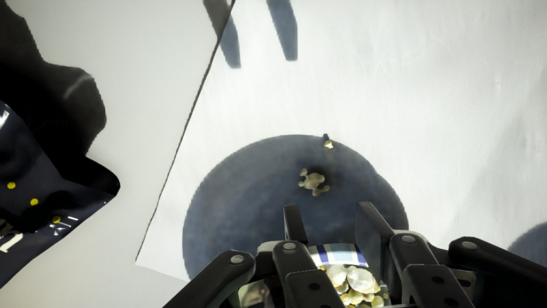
* **distance from camera to the spot at pixel (184, 18):** 19.6 cm
* **straight-line distance the spot at pixel (184, 18) to the spot at pixel (21, 39):** 9.1 cm
* **the spot at pixel (21, 39) observed depth:** 19.5 cm
* **line length the spot at pixel (118, 142) to the spot at pixel (358, 222):** 14.5 cm
* **estimated depth of the spot at pixel (478, 248):** 11.6 cm
* **nearest to cam (the spot at pixel (118, 142)|the spot at pixel (358, 222)):** The spot at pixel (358, 222)
* **the spot at pixel (203, 151) camera depth:** 21.4 cm
